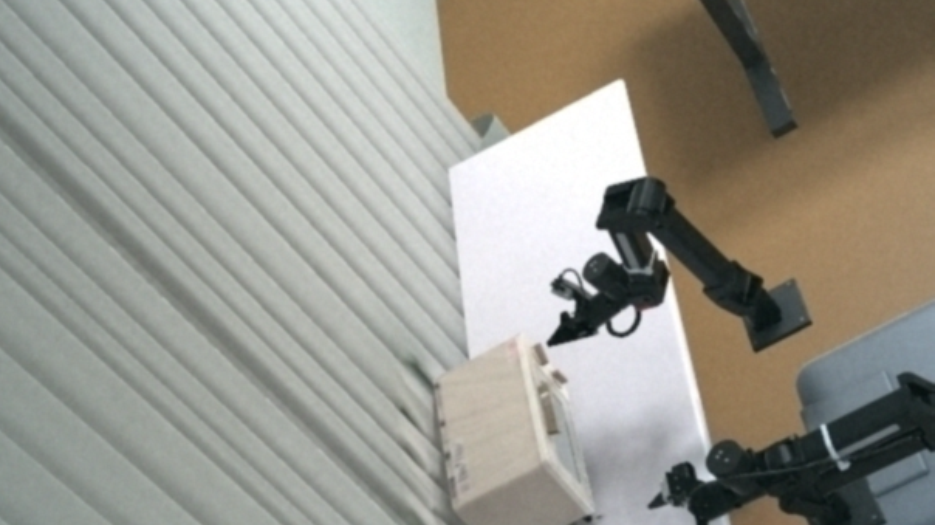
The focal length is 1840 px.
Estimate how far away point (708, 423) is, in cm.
449.8
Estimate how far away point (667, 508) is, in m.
3.42
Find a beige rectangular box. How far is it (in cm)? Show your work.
Pixel: (522, 446)
Edges: (444, 459), (576, 432)
Apparent size = √((576 - 444)² + (459 - 432)²) = 135 px
True size ≈ 27.4 cm
Distance from the camera = focal length × true size / apparent size = 1840 × 27.4 / 135 = 373.5 cm
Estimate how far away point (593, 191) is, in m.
4.14
